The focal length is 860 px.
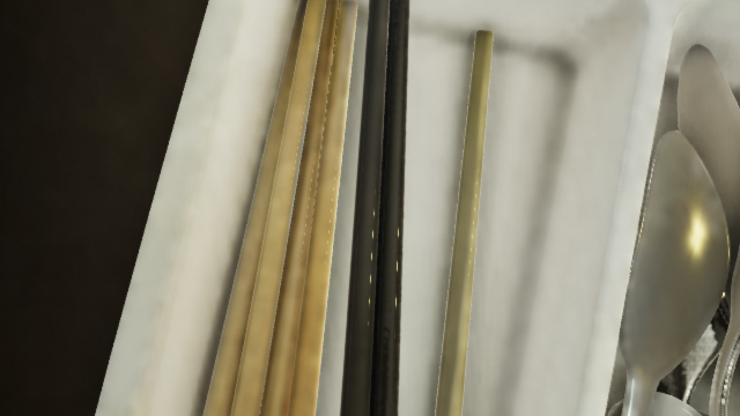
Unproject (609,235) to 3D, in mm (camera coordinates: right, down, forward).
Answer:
(51, 6, 182)

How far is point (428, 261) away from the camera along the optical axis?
0.225 meters

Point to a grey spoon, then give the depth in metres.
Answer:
(685,210), 0.200 metres

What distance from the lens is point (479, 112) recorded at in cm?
22.3

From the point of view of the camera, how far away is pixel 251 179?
0.224 meters

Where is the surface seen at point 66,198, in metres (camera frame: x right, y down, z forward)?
(-0.081, -0.003, 0.230)

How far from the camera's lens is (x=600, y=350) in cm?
17.8

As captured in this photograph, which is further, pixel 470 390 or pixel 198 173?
pixel 470 390

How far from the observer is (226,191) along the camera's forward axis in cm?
20.7

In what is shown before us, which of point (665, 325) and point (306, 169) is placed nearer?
point (665, 325)

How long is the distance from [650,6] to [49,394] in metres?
0.174

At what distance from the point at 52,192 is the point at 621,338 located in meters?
0.149

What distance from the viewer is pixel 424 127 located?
0.757 feet

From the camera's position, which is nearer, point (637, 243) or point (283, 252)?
point (637, 243)

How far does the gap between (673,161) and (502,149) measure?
46 millimetres

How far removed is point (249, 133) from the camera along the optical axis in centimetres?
21.5

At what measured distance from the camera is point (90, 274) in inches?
8.92

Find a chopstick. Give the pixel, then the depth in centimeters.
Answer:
(389, 391), 15.7 centimeters

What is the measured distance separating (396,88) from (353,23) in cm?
6.7
